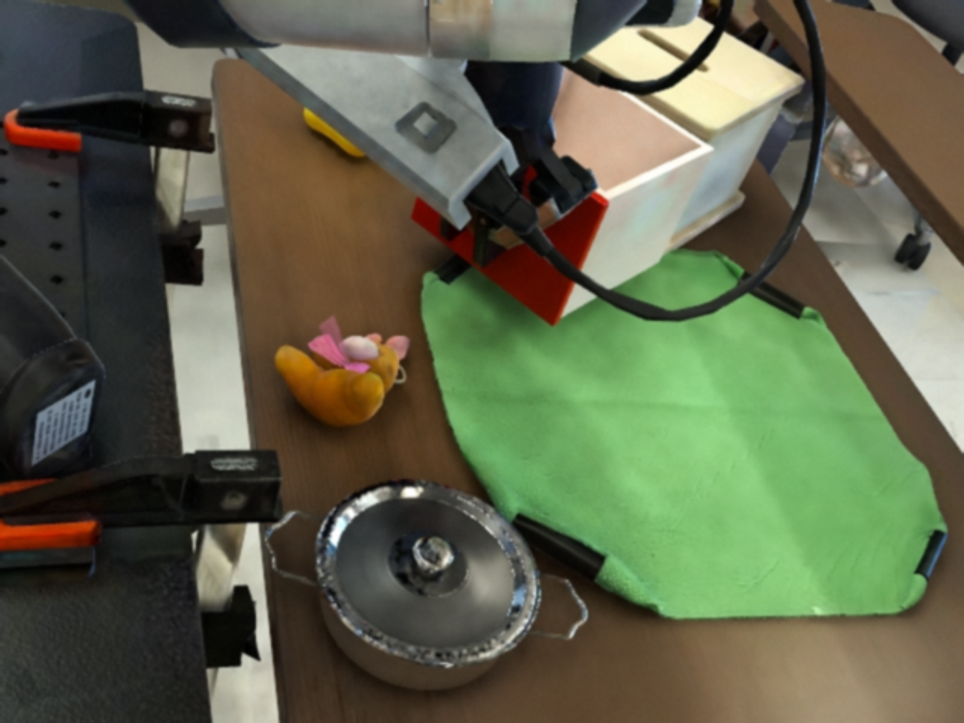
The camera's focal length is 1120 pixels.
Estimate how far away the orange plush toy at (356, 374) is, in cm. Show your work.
Real size ≈ 5.2 cm
Endpoints: (322, 324), (379, 407)
Apparent size = √((379 - 322)² + (407 - 324)²) = 101 px
Distance from the camera = focal length × real size / apparent size = 1120 × 5.2 / 101 = 57.7 cm
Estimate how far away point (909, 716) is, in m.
0.544
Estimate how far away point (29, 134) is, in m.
0.591
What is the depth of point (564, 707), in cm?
49.1
